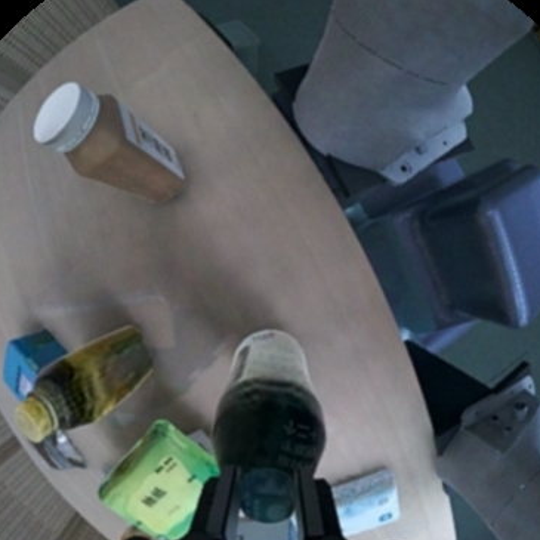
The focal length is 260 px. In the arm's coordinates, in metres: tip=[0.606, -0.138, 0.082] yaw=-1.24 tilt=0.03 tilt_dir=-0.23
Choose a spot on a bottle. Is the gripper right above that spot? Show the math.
Bottle: pixel (114, 361)
Where the gripper would land: (267, 479)
Offset right in the image ~ -0.137 m
Offset up in the image ~ 0.012 m
Image right, in the arm's axes = (cos(yaw), sin(yaw)) = (cos(-1.24), sin(-1.24)) = (0.325, -0.946)
Image up, in the arm's axes = (-sin(yaw), cos(yaw)) = (0.946, 0.325)
Move = offset right * image right + offset up * image up = -0.137 * (0.325, -0.946) + 0.012 * (0.946, 0.325) = (-0.033, 0.134) m
New position = tip + move = (0.606, -0.138) + (-0.033, 0.134) = (0.573, -0.004) m
Length of the move = sqrt((-0.033)**2 + 0.134**2) = 0.138 m
Lined up (within 0.02 m)? 0.138 >= 0.02, so no
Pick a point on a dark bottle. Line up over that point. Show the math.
Dark bottle: pixel (270, 401)
Where the gripper would land: (267, 479)
Offset right in the image ~ 0.002 m
Offset up in the image ~ 0.028 m
Image right, in the arm's axes = (cos(yaw), sin(yaw)) = (cos(-1.24), sin(-1.24)) = (0.325, -0.946)
Image up, in the arm's axes = (-sin(yaw), cos(yaw)) = (0.946, 0.325)
Move = offset right * image right + offset up * image up = 0.002 * (0.325, -0.946) + 0.028 * (0.946, 0.325) = (0.027, 0.007) m
New position = tip + move = (0.606, -0.138) + (0.027, 0.007) = (0.633, -0.131) m
Length of the move = sqrt(0.027**2 + 0.007**2) = 0.028 m
Lined up before the move (within 0.02 m)? 0.028 >= 0.02, so no
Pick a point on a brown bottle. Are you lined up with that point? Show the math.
Brown bottle: pixel (136, 173)
Where the gripper would land: (267, 479)
Offset right in the image ~ -0.102 m
Offset up in the image ~ 0.167 m
Image right, in the arm's axes = (cos(yaw), sin(yaw)) = (cos(-1.24), sin(-1.24)) = (0.325, -0.946)
Image up, in the arm's axes = (-sin(yaw), cos(yaw)) = (0.946, 0.325)
Move = offset right * image right + offset up * image up = -0.102 * (0.325, -0.946) + 0.167 * (0.946, 0.325) = (0.125, 0.151) m
New position = tip + move = (0.606, -0.138) + (0.125, 0.151) = (0.731, 0.013) m
Length of the move = sqrt(0.125**2 + 0.151**2) = 0.196 m
Lined up (within 0.02 m)? 0.196 >= 0.02, so no
